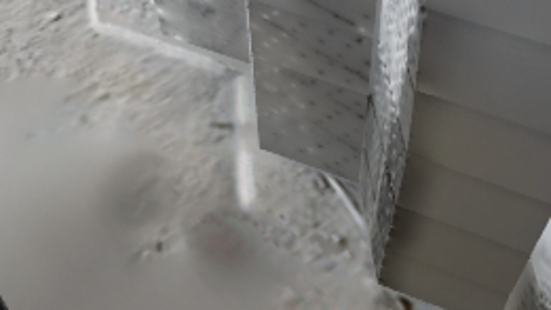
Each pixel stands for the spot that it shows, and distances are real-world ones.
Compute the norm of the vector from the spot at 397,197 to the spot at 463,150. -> 9.6 centimetres
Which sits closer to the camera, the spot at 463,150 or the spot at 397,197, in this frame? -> the spot at 463,150
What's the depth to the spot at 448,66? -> 44.8 centimetres
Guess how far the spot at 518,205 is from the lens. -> 52.9 centimetres
